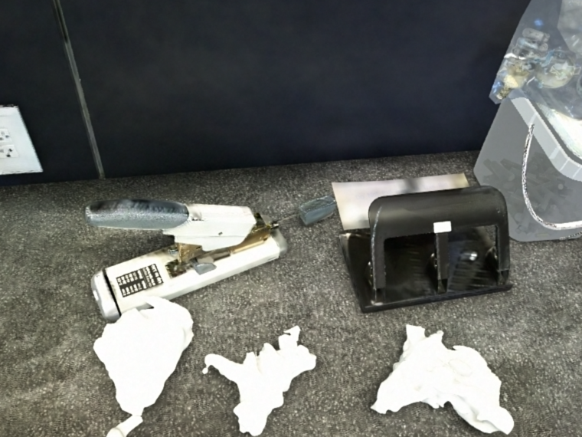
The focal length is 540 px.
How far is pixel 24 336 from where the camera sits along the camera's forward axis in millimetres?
789

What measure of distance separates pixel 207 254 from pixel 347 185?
1.003 ft

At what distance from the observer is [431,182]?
1.048 m

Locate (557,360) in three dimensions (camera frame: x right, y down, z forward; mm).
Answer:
(415, 221, 853)

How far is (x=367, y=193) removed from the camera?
39.96 inches

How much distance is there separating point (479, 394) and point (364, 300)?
0.213 m

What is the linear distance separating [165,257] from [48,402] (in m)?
0.261

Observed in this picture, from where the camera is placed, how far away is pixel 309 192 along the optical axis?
100.5 centimetres

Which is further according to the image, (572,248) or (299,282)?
(572,248)

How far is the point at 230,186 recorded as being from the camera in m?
0.995

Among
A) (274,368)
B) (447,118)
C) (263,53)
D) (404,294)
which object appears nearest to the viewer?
(274,368)

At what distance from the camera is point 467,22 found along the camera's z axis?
848 millimetres

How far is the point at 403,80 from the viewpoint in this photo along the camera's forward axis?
36.24 inches

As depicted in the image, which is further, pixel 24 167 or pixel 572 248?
pixel 572 248

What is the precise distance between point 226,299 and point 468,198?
1.360 ft

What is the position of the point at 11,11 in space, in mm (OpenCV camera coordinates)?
(-362, -268, 692)

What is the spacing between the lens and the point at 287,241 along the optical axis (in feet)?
3.067
